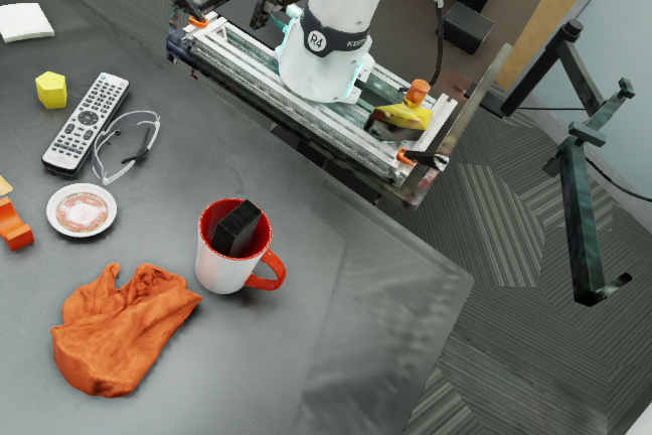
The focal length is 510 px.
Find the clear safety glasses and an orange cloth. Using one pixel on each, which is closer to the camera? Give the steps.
Clear safety glasses: pixel (119, 125), depth ~ 78.5 cm
Orange cloth: pixel (97, 317), depth ~ 59.5 cm
Depths: 59.5 < 78.5
Closer to the camera: orange cloth
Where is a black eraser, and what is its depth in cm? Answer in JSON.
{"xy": [233, 243], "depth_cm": 59.2}
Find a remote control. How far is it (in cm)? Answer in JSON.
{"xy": [60, 154], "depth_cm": 71.1}
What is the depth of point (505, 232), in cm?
210.8
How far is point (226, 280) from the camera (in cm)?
64.3
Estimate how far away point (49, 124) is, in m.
0.761
